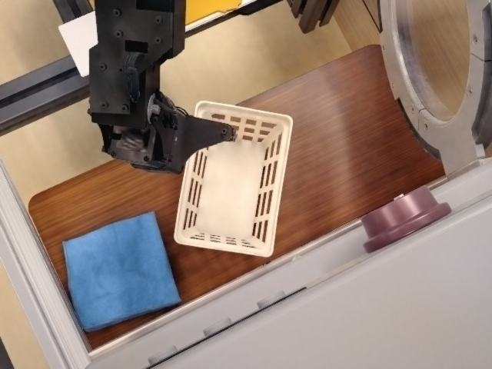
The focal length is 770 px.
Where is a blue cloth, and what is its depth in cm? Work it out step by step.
Location: (130, 287)
Edges: (68, 287), (167, 257)
Apparent size = √((167 - 68)² + (287 - 257)²) = 103 px
True size ≈ 10.5 cm
Distance from the camera = focal length × true size / apparent size = 770 × 10.5 / 103 = 78.5 cm
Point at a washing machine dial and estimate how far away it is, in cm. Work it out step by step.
Location: (416, 217)
Edges: (366, 234), (435, 199)
Apparent size = √((435 - 366)² + (234 - 199)²) = 77 px
True size ≈ 3.9 cm
Distance from the camera = focal length × true size / apparent size = 770 × 3.9 / 77 = 39.0 cm
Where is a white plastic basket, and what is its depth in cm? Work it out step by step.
Location: (224, 212)
Edges: (222, 250), (244, 107)
Apparent size = √((244 - 222)² + (250 - 107)²) = 145 px
True size ≈ 14.7 cm
Distance from the camera = focal length × true size / apparent size = 770 × 14.7 / 145 = 78.1 cm
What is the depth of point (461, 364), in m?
0.34
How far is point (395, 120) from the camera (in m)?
0.85
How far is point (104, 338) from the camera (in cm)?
79.3
